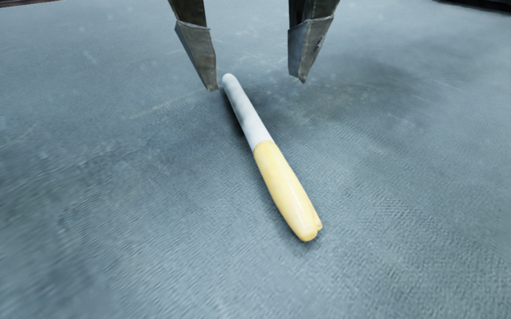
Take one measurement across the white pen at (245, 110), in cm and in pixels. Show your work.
Physical span ~ 1.1 cm
Edge pixels: (236, 115), (253, 107)
Apparent span = sqrt((253 - 236)**2 + (115 - 107)**2) = 19 px
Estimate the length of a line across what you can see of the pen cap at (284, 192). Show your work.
Physical span ~ 1.4 cm
Edge pixels: (273, 199), (300, 183)
Apparent span = sqrt((300 - 273)**2 + (199 - 183)**2) = 31 px
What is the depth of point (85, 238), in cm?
10.3
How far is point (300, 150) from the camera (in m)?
0.147
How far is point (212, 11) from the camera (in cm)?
35.2
